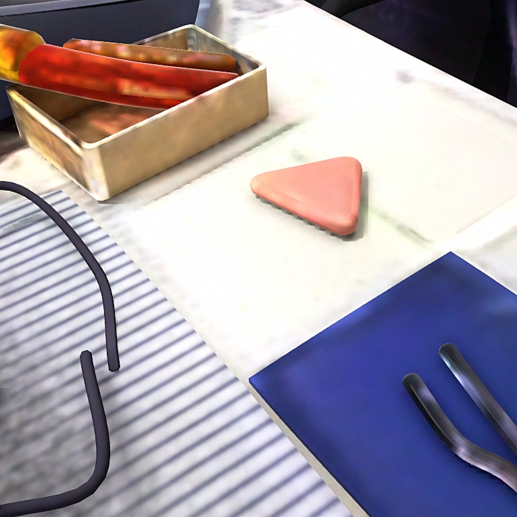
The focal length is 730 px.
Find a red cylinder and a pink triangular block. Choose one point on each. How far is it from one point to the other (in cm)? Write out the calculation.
Red cylinder: pixel (13, 51), depth ≈ 27.5 cm
Pink triangular block: pixel (295, 189), depth ≈ 26.2 cm
Offset in the image plane ≈ 11.8 cm
Depth offset = 27.5 − 26.2 = 1.3 cm
Total distance = √(offset in the image plane² + depth offset²) = √(11.8² + 1.3²) = 11.9 cm
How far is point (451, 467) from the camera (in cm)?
17.8
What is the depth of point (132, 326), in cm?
21.6
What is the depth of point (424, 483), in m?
0.175
